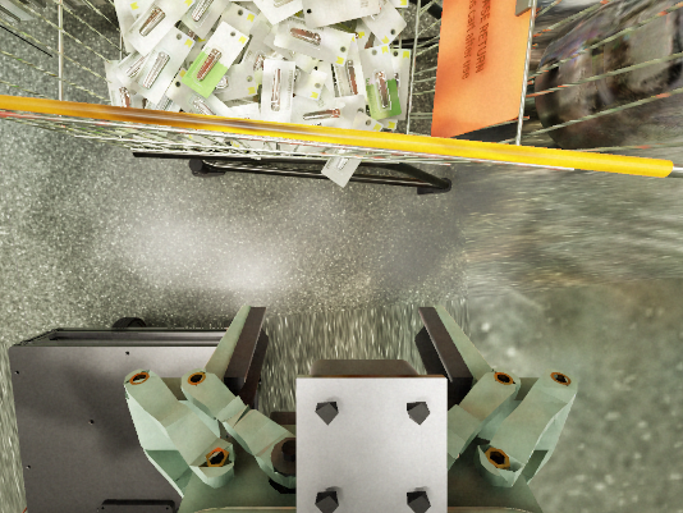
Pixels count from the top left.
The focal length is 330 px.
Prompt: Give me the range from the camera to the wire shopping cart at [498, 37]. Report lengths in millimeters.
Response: It's roughly 425 millimeters from the lens.

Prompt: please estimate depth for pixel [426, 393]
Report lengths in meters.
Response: Around 0.061 meters.

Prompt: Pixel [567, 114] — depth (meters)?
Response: I'd say 0.961 meters.

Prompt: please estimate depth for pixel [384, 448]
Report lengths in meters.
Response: It's roughly 0.060 meters from the lens.

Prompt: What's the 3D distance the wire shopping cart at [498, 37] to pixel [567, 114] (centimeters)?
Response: I'd say 69.6 centimeters.

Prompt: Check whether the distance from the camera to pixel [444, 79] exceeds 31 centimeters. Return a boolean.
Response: True

